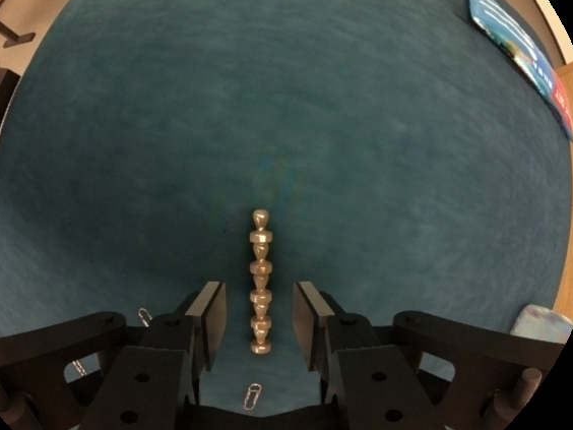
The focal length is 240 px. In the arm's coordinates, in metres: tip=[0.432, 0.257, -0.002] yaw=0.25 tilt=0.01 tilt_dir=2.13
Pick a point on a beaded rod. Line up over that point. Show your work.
Beaded rod: pixel (265, 296)
Going straight down, the gripper lands at: (259, 290)
Error right in the picture ≈ 0.003 m
Error up in the picture ≈ -0.003 m
Picture right, in the arm's axes = (cos(yaw), sin(yaw)) = (cos(0.25), sin(0.25)) = (0.969, 0.247)
Picture up, in the arm's axes = (-sin(yaw), cos(yaw)) = (-0.247, 0.969)
Move = error right × picture right + error up × picture up = 0.003 × (0.969, 0.247) + (-0.003) × (-0.247, 0.969) = (0.004, -0.002) m
Goal = tip + move = (0.432, 0.257) + (0.004, -0.002) = (0.436, 0.255) m
Distance to move = √(0.004² + (-0.002)²) = 0.004 m
Already lined up (within 0.02 m)? 0.004 < 0.02, so yes
